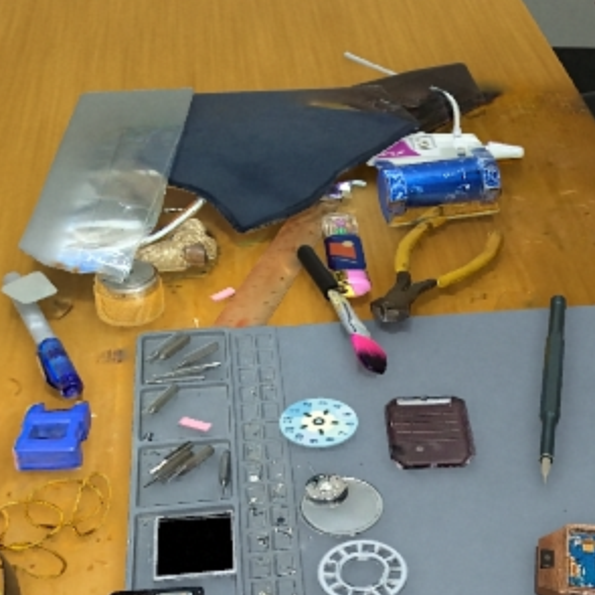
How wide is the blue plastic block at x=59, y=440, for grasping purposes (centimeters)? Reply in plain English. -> Probably around 3.0cm.
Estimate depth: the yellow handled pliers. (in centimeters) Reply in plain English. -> That's 67.4cm.
